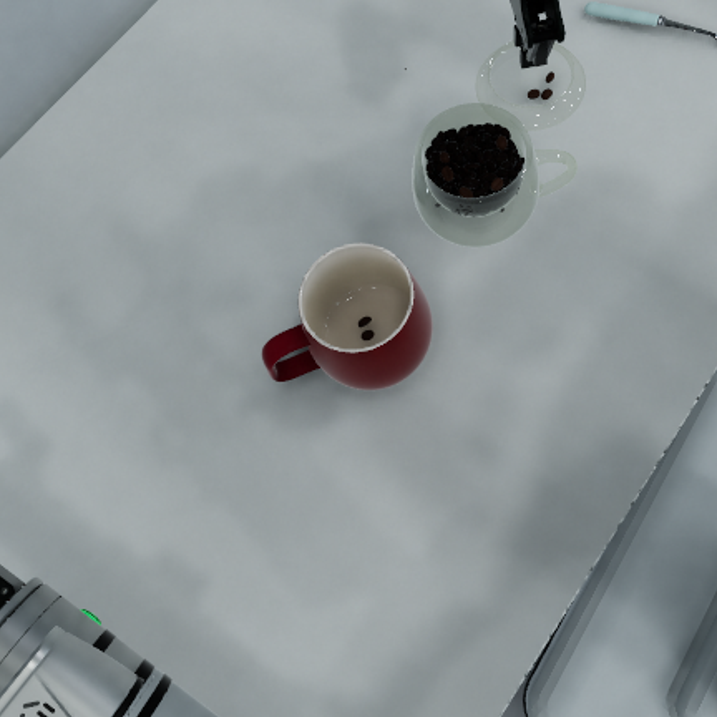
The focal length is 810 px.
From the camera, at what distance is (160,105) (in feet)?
2.351

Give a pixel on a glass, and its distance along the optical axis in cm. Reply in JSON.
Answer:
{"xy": [435, 211], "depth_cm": 58.0}

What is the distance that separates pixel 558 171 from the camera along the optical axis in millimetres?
633

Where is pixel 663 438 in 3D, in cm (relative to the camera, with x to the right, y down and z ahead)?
(21.0, 5.4, 56.2)

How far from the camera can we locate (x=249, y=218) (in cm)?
66.7

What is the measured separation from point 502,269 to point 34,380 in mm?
376

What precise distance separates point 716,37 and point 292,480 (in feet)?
1.616

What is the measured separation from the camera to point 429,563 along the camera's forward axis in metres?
0.565

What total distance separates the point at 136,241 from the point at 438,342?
0.269 m

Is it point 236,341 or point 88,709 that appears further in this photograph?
point 236,341

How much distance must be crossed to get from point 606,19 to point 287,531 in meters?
0.497

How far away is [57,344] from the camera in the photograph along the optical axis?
0.661 metres

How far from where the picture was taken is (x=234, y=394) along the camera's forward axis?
0.624m

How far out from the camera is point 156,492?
612 millimetres

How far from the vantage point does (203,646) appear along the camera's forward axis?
1.888 feet

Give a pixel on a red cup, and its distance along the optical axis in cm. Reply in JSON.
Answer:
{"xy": [374, 271], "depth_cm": 60.5}

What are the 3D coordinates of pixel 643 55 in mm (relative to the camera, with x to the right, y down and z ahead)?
(241, -255, 651)

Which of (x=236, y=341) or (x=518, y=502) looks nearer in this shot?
(x=518, y=502)
